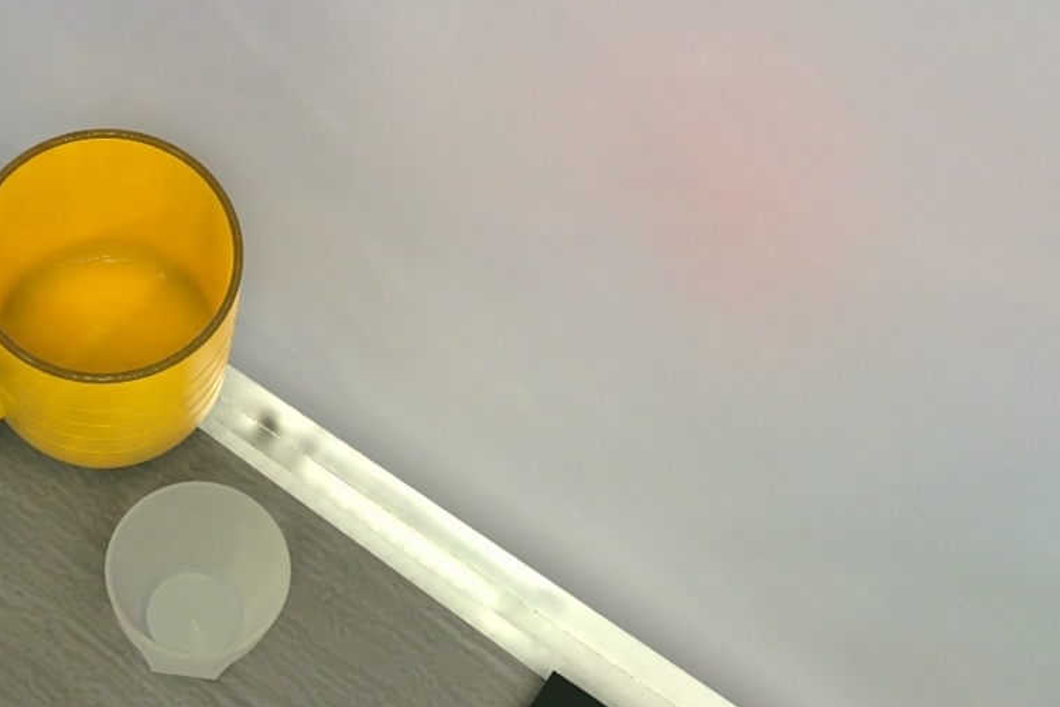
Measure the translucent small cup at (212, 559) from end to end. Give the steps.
Physical size ≈ 5.7 cm
Opposite edges: (126, 634), (268, 512)
Size in the image = √((268 − 126)² + (634 − 512)²) = 187 px
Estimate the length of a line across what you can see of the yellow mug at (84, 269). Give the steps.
Physical size ≈ 11.2 cm
Opposite edges: (48, 455), (112, 128)
Size in the image = √((112 − 48)² + (455 − 128)²) = 333 px
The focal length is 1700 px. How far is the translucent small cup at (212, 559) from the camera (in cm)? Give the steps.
Depth = focal length × physical size / size in the image = 1700 × 5.7 / 187 = 51.8 cm
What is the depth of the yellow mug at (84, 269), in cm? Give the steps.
Depth = focal length × physical size / size in the image = 1700 × 11.2 / 333 = 57.2 cm
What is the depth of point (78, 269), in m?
0.615
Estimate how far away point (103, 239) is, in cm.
61.2
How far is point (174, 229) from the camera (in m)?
0.592
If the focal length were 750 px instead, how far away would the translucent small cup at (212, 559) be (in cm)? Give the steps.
Depth = focal length × physical size / size in the image = 750 × 5.7 / 187 = 22.9 cm
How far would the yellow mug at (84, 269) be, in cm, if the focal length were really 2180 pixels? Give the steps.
Depth = focal length × physical size / size in the image = 2180 × 11.2 / 333 = 73.3 cm
